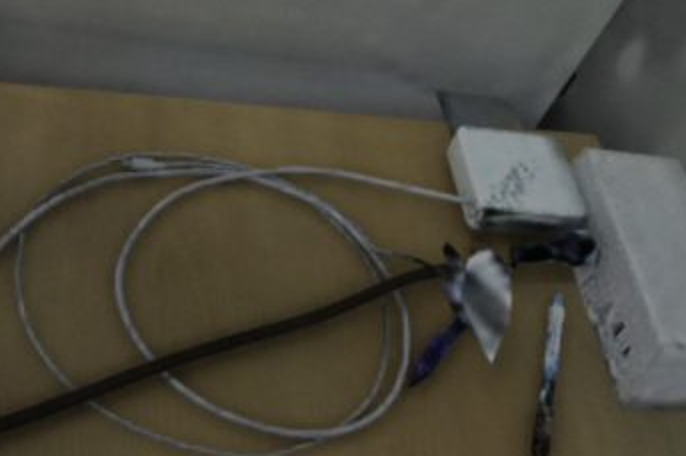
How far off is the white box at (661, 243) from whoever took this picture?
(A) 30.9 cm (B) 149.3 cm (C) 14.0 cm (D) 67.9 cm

D

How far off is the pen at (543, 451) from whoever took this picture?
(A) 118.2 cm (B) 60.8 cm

B

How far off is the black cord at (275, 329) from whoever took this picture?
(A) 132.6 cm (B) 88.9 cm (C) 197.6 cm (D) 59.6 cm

D

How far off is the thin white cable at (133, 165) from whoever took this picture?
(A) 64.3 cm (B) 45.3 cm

A

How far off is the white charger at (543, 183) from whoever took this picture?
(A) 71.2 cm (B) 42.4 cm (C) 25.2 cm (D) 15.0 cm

A

